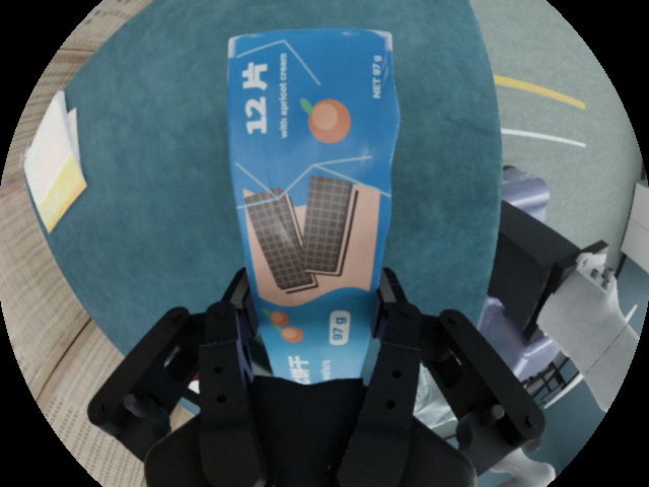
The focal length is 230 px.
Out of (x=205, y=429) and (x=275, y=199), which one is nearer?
(x=205, y=429)

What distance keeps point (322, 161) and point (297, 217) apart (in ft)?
0.068

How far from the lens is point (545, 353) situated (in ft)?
0.989

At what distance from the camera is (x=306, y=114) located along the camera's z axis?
0.061 meters

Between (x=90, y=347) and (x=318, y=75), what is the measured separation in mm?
869

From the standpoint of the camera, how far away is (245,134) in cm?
6.4

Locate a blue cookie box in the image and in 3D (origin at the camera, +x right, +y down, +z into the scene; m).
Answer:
(323, 95), at (0.000, -0.045, 0.059)

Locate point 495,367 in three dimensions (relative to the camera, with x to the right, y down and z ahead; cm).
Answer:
(5.3, 3.9, 4.9)

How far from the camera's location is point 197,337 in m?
0.071

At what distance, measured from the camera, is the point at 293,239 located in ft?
0.261

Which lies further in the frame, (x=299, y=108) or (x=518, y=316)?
(x=518, y=316)

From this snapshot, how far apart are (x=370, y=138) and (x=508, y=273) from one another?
1.461 ft

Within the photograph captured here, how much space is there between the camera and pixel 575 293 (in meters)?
0.183

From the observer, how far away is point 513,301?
32.0 centimetres

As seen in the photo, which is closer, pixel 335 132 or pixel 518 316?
pixel 335 132

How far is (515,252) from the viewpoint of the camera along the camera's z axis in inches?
12.16

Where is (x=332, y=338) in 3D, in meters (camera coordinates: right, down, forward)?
(0.004, 0.046, 0.104)

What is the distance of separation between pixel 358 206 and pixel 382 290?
3.7cm
